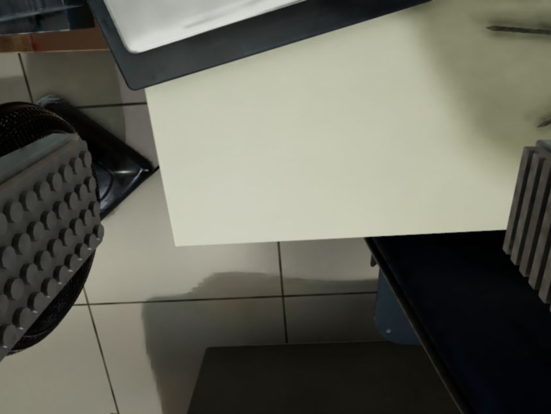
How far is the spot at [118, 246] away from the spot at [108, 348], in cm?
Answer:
36.1 cm
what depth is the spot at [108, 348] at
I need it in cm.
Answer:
147.4 cm
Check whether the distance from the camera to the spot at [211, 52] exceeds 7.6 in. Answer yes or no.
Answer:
yes
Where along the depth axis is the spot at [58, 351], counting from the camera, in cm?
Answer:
149.0 cm
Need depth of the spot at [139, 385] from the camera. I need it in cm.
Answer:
152.7 cm
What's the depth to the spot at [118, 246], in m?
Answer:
1.329 m
